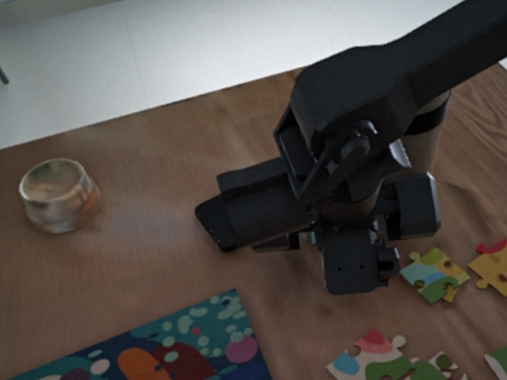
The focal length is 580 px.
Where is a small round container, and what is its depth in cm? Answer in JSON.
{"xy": [51, 208], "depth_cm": 65.9}
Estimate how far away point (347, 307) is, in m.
0.594
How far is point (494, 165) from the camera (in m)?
0.708
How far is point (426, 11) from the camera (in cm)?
228.7
